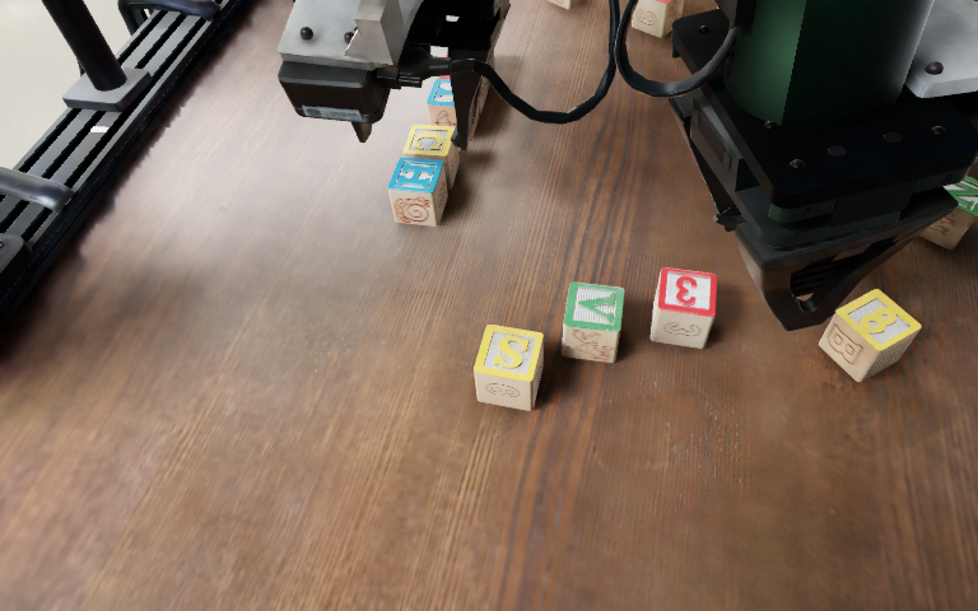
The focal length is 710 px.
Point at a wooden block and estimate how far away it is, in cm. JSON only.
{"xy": [689, 309], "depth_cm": 37.1}
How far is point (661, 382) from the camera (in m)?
0.381
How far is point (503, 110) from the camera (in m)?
0.530
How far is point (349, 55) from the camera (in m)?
0.295
